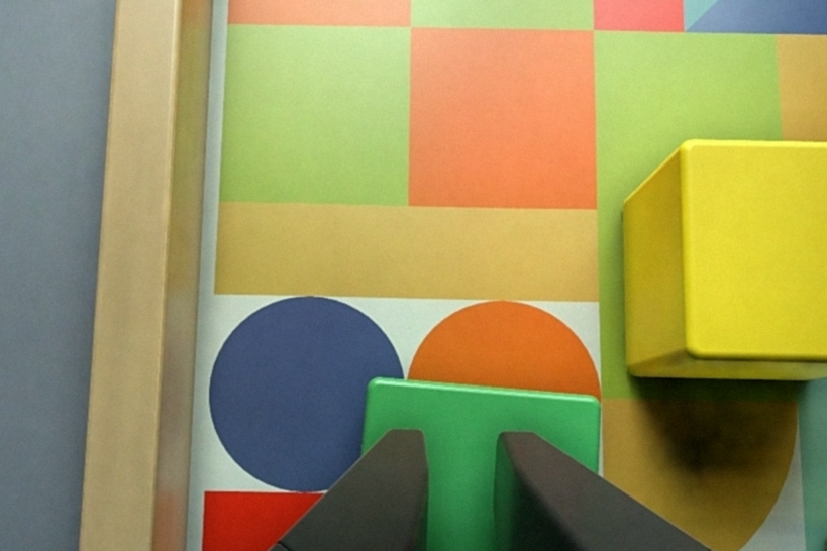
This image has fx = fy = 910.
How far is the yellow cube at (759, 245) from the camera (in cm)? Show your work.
Physical size ≈ 3.3 cm
Edges: (759, 141), (759, 379)
Apparent size = 379 − 141 = 238 px
Depth = focal length × physical size / apparent size = 910 × 3.3 / 238 = 12.6 cm
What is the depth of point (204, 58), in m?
0.145
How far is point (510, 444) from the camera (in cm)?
9.8
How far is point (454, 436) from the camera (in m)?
0.111
